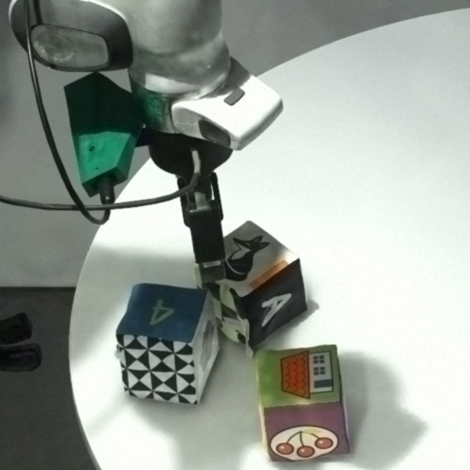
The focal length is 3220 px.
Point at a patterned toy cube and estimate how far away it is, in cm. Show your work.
Position in the image: (171, 343)
Edges: (161, 400), (172, 286)
Size in pixels = sqrt((172 - 161)^2 + (400 - 286)^2) = 115 px
Actual size ≈ 11.0 cm
Distance = focal length * actual size / size in pixels = 3220 * 11.0 / 115 = 308.0 cm
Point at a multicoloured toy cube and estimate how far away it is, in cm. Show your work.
Position in the image: (317, 412)
Edges: (295, 348), (308, 460)
Size in pixels = sqrt((308 - 295)^2 + (460 - 348)^2) = 113 px
Actual size ≈ 10.5 cm
Distance = focal length * actual size / size in pixels = 3220 * 10.5 / 113 = 299.2 cm
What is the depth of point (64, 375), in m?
4.193
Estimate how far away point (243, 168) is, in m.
3.352
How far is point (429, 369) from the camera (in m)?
3.126
